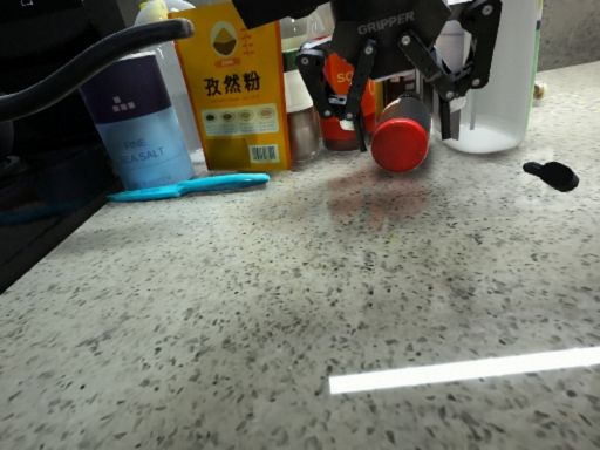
Of the two, the turquoise knife at <237, 181> and the small dark sauce bottle at <410, 143>, which one is farther back? Answer in JSON.
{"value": "turquoise knife"}
which one closer to camera, pixel <114, 157> or pixel <5, 297>? Answer in JSON.
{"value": "pixel <5, 297>"}
What's the depth of pixel <200, 38> in this frame, in centimeters? Answer in JSON.
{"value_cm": 32.9}
What's the camera depth reading for pixel <374, 433>, in centimeters? Answer in JSON.
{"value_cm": 11.5}
distance from the turquoise knife at <237, 181> to the small dark sauce bottle at <410, 143>, in centimeters? Answer in JSON.
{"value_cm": 16.6}
How far away from the viewer does pixel <370, 231> sit, in centimeters? Answer in JSON.
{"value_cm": 22.6}
Would you say pixel <341, 54> is behind pixel <410, 272>, depth-wise, from the camera's view? Answer in JSON.
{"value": true}
